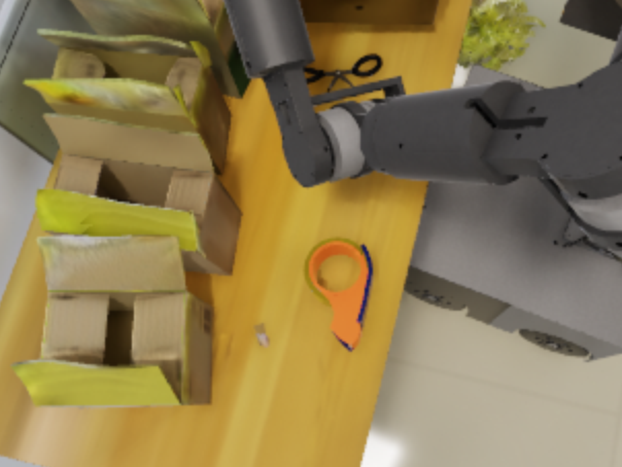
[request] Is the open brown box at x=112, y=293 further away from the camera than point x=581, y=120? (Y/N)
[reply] Y
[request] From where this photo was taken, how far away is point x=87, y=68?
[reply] Roughly 78.8 centimeters
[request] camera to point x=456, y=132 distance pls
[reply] Roughly 37.4 centimeters
